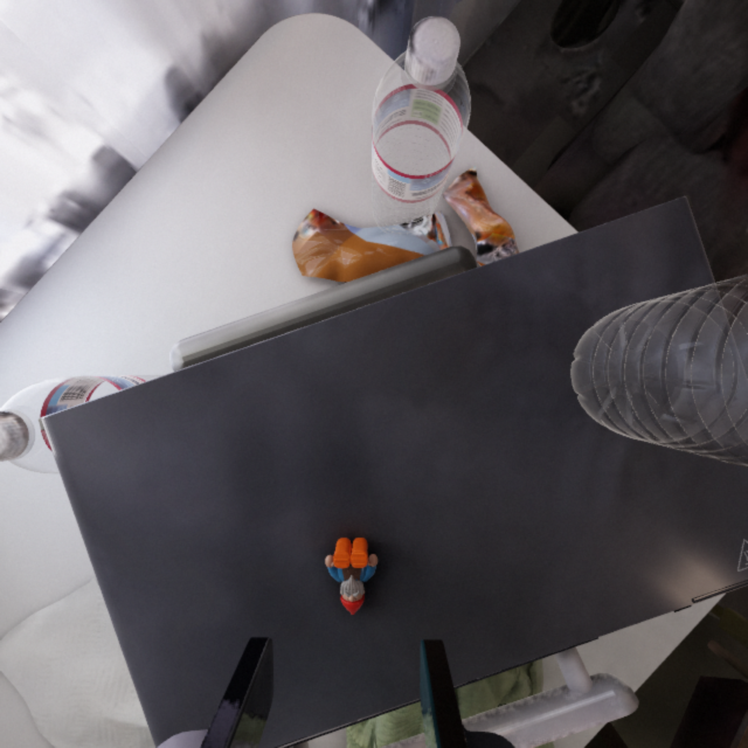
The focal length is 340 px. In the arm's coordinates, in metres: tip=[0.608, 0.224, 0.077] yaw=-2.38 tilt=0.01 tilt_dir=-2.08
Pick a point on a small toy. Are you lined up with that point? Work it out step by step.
Small toy: pixel (345, 572)
Going straight down, the gripper lands at: (355, 568)
Gap right in the picture ~ -0.006 m
Gap up in the picture ~ -0.002 m
Picture right, in the arm's axes = (cos(yaw), sin(yaw)) = (cos(-2.38), sin(-2.38)) = (-0.724, -0.690)
Picture up, in the arm's axes = (-sin(yaw), cos(yaw)) = (0.690, -0.724)
Move = gap right * picture right + gap up * picture up = -0.006 * (-0.724, -0.690) + (-0.002) * (0.690, -0.724) = (0.003, 0.006) m
New position = tip + move = (0.608, 0.224) + (0.003, 0.006) = (0.611, 0.230) m
Distance to move = sqrt(0.003**2 + 0.006**2) = 0.007 m
Lined up (within 0.02 m)? 0.007 < 0.02, so yes
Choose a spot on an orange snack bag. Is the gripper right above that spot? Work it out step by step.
Orange snack bag: pixel (464, 199)
Going straight down, the gripper lands at: (355, 568)
Gap right in the picture ~ 0.102 m
Gap up in the picture ~ 0.271 m
Picture right, in the arm's axes = (cos(yaw), sin(yaw)) = (cos(-2.38), sin(-2.38)) = (-0.724, -0.690)
Picture up, in the arm's axes = (-sin(yaw), cos(yaw)) = (0.690, -0.724)
Move = gap right * picture right + gap up * picture up = 0.102 * (-0.724, -0.690) + 0.271 * (0.690, -0.724) = (0.113, -0.267) m
New position = tip + move = (0.608, 0.224) + (0.113, -0.267) = (0.721, -0.043) m
Distance to move = sqrt(0.113**2 + (-0.267)**2) = 0.290 m
Lined up (within 0.02 m)? 0.290 >= 0.02, so no
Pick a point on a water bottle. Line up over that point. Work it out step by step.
Water bottle: pixel (424, 153)
Going straight down, the gripper lands at: (355, 568)
Gap right in the picture ~ 0.042 m
Gap up in the picture ~ 0.235 m
Picture right, in the arm's axes = (cos(yaw), sin(yaw)) = (cos(-2.38), sin(-2.38)) = (-0.724, -0.690)
Picture up, in the arm's axes = (-sin(yaw), cos(yaw)) = (0.690, -0.724)
Move = gap right * picture right + gap up * picture up = 0.042 * (-0.724, -0.690) + 0.235 * (0.690, -0.724) = (0.132, -0.199) m
New position = tip + move = (0.608, 0.224) + (0.132, -0.199) = (0.740, 0.025) m
Distance to move = sqrt(0.132**2 + (-0.199)**2) = 0.239 m
Lined up to begin with (within 0.02 m)? 0.239 >= 0.02, so no
